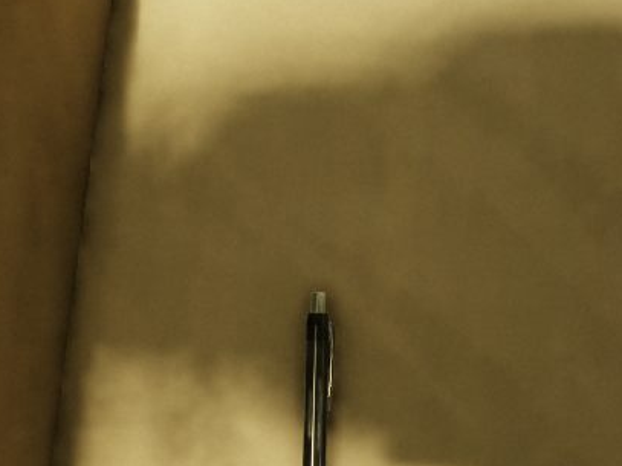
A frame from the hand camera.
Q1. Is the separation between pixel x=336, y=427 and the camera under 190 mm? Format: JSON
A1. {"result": false}

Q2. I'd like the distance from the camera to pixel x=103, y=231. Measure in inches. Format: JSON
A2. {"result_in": 15.2}

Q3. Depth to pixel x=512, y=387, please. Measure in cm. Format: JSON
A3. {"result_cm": 34.9}

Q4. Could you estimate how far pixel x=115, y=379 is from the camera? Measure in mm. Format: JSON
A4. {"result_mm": 373}

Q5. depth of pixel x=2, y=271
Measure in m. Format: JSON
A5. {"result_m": 0.310}

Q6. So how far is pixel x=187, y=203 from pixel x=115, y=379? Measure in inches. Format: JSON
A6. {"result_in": 4.1}

